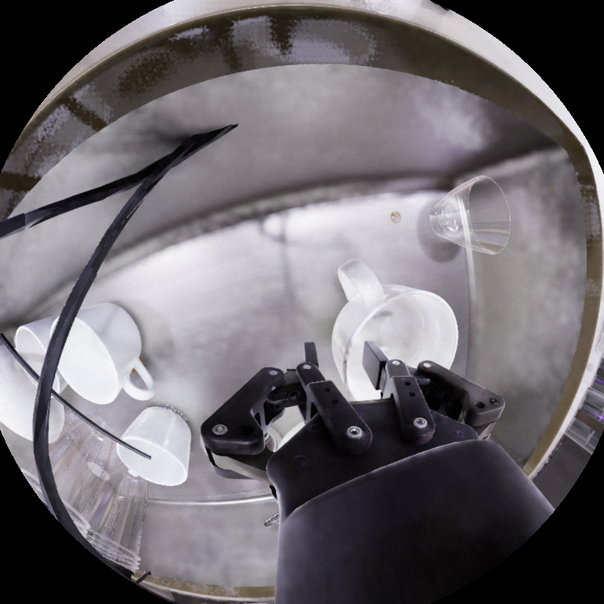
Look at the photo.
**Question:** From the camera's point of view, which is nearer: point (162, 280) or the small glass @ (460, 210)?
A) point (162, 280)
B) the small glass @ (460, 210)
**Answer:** B) the small glass @ (460, 210)

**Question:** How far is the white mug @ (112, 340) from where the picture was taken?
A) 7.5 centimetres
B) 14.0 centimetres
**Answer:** B) 14.0 centimetres

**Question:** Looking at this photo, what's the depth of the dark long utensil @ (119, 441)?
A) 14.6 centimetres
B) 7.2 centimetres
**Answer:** A) 14.6 centimetres

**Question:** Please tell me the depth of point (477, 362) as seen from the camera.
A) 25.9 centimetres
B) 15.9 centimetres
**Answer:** A) 25.9 centimetres

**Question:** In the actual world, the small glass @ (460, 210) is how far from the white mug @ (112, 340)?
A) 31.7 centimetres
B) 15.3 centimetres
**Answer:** A) 31.7 centimetres

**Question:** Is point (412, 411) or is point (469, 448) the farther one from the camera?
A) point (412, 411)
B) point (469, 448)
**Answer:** A) point (412, 411)

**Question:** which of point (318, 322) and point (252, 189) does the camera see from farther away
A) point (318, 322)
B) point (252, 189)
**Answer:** A) point (318, 322)

